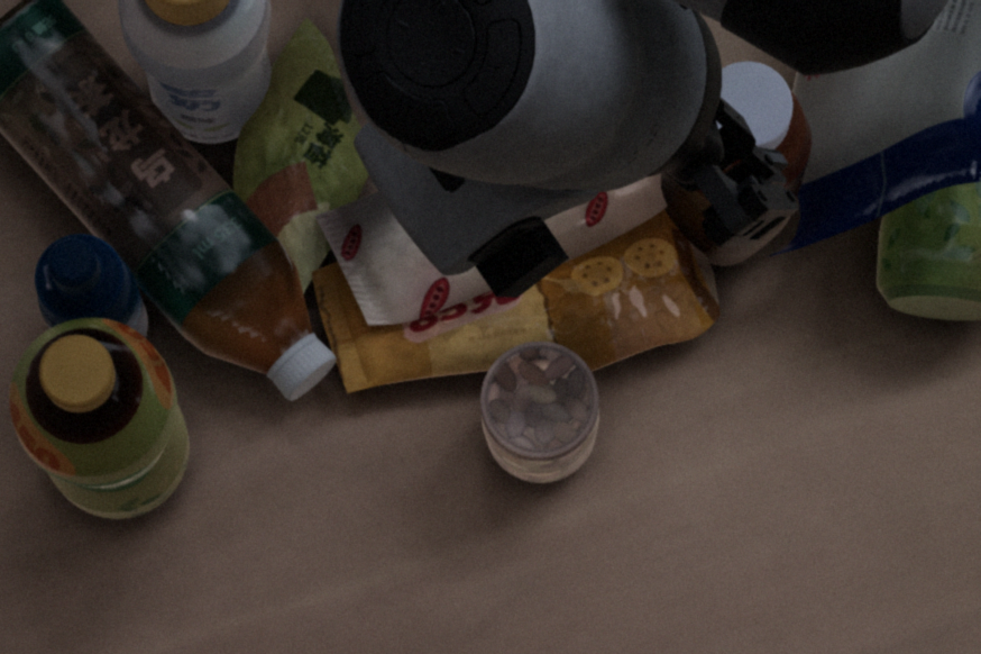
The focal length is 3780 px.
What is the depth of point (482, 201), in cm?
136.2
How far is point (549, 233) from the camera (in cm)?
141.0
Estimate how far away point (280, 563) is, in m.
1.74
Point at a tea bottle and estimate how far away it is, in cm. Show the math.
Location: (138, 159)
Opposite edges: (92, 232), (190, 144)
Apparent size = √((190 − 92)² + (232 − 144)²) = 132 px
Physical size ≈ 6.1 cm
Distance = focal length × physical size / apparent size = 3780 × 6.1 / 132 = 174.7 cm
